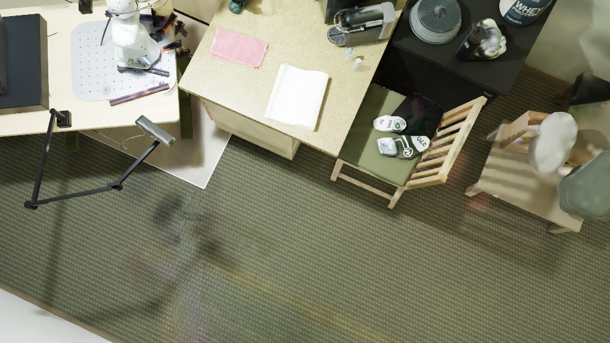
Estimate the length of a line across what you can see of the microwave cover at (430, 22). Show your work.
Real size ≈ 25.6 cm
Edges: (409, 22), (461, 22)
Size in pixels = 461 - 409 = 52 px
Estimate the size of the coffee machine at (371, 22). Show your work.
Real size ≈ 33.6 cm
Edges: (327, 31), (396, 18)
Size in pixels = √((396 - 327)² + (31 - 18)²) = 70 px
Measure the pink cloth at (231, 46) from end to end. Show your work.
Real size ≈ 26.3 cm
Edges: (212, 41), (264, 55)
Size in pixels = √((264 - 212)² + (55 - 41)²) = 54 px
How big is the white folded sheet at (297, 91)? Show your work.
Real size ≈ 27.9 cm
Edges: (289, 123), (304, 70)
Size in pixels = √((304 - 289)² + (123 - 70)²) = 55 px
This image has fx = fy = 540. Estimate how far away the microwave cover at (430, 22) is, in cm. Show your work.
Distance from the camera = focal length × real size / size in pixels = 540 × 25.6 / 52 = 265.8 cm
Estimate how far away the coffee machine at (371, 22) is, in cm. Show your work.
Distance from the camera = focal length × real size / size in pixels = 540 × 33.6 / 70 = 259.2 cm
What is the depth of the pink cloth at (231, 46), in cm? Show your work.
Distance from the camera = focal length × real size / size in pixels = 540 × 26.3 / 54 = 263.0 cm
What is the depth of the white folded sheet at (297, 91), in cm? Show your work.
Distance from the camera = focal length × real size / size in pixels = 540 × 27.9 / 55 = 273.9 cm
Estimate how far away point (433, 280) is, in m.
3.286
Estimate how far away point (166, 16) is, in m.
2.779
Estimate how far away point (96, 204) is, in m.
3.331
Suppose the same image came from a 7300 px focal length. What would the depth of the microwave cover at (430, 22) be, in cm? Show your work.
Distance from the camera = focal length × real size / size in pixels = 7300 × 25.6 / 52 = 3593.8 cm
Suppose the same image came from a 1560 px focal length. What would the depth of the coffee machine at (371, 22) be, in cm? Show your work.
Distance from the camera = focal length × real size / size in pixels = 1560 × 33.6 / 70 = 748.8 cm
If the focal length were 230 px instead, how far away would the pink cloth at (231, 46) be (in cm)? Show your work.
Distance from the camera = focal length × real size / size in pixels = 230 × 26.3 / 54 = 112.0 cm
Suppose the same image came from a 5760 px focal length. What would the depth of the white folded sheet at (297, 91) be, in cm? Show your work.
Distance from the camera = focal length × real size / size in pixels = 5760 × 27.9 / 55 = 2921.9 cm
